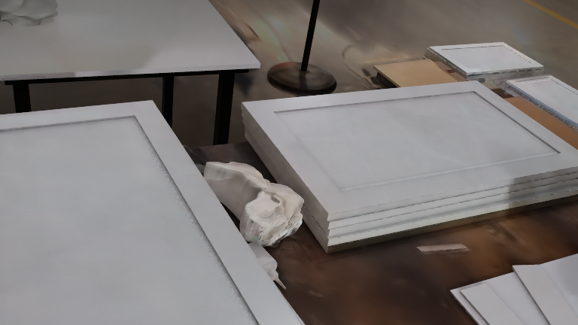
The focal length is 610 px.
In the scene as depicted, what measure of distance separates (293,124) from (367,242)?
310 mm

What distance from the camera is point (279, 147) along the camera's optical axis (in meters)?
1.155

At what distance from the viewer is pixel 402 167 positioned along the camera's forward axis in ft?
3.827

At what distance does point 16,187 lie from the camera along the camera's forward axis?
919mm

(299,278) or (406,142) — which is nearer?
(299,278)

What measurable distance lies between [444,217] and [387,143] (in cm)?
20.0

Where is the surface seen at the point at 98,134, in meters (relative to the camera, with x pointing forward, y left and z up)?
(1.078, 0.338, 0.050)

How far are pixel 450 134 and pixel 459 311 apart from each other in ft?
1.502

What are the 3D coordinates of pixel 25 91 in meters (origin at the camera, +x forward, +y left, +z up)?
(1.726, 0.751, 0.203)

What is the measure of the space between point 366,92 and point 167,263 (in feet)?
2.425

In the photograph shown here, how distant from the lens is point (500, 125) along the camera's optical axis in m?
1.379

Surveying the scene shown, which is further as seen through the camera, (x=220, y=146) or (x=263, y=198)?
(x=220, y=146)

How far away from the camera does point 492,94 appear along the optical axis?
150.5 cm

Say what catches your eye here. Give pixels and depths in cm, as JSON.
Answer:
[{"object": "white rag", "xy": [273, 219], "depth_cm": 97.6}, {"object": "white trim strip", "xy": [529, 273], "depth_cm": 105.1}, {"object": "white panel", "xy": [509, 285], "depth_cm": 102.6}]

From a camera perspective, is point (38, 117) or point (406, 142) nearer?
point (38, 117)

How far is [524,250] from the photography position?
1124 mm

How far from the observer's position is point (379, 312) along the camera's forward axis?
0.941 m

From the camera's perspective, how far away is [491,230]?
1.163 m
